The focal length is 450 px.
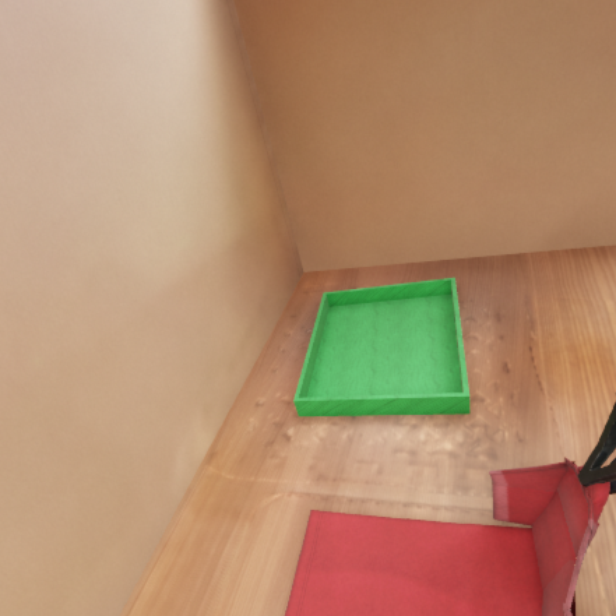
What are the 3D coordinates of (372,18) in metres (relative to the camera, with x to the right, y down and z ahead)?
(0.110, -0.519, 0.909)

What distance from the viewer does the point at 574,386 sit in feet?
2.380

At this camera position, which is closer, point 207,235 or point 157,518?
point 157,518

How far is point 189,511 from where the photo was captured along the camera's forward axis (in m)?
0.663

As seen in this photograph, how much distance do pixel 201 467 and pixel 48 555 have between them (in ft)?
0.994

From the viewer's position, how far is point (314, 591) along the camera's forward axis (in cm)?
52.3

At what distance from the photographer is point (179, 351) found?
0.707m

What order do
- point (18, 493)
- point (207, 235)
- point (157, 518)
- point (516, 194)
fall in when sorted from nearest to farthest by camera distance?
1. point (18, 493)
2. point (157, 518)
3. point (207, 235)
4. point (516, 194)

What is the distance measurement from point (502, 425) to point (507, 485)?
18.7 centimetres

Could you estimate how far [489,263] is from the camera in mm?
1075

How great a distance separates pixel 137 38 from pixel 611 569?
0.885m

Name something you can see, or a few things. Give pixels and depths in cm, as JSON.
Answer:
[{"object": "box", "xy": [409, 323], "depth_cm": 94.4}]

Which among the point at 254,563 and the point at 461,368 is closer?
the point at 254,563

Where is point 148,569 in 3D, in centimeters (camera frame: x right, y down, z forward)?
(-22.8, 37.4, 59.3)

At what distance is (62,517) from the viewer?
0.475 meters

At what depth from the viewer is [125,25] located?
63.9 centimetres

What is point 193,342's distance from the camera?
0.744m

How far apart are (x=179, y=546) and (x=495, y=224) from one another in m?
0.904
